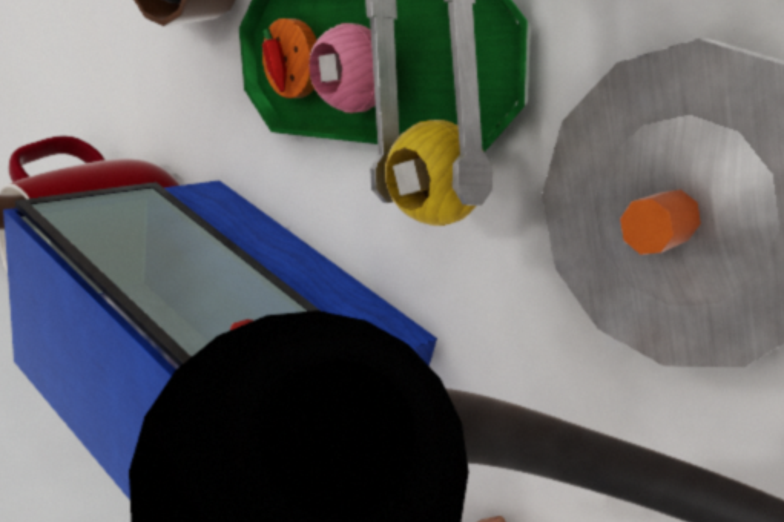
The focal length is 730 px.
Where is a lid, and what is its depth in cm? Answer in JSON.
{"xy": [665, 220], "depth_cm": 20.9}
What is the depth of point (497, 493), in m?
0.346
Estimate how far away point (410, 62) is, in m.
0.309
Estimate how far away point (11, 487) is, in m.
0.494
